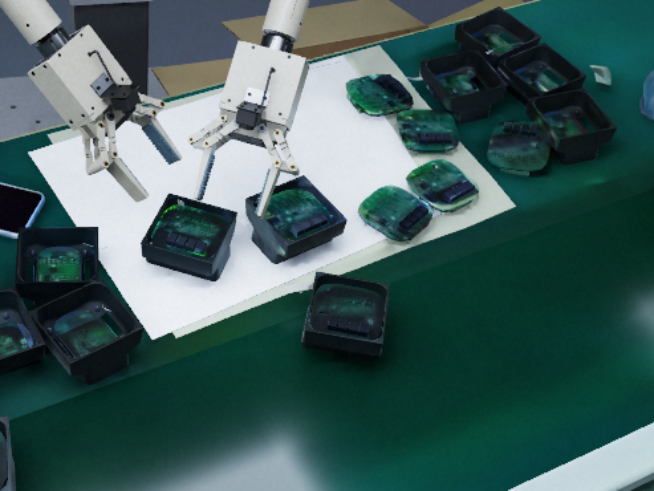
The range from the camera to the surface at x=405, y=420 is 136 centimeters.
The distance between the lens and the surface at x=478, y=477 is 132 centimeters.
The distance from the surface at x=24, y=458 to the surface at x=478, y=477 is 47 centimeters.
